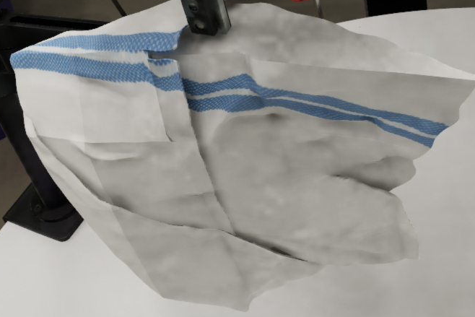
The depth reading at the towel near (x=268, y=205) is 49.6 cm.
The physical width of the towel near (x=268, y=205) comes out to 25.3 cm.
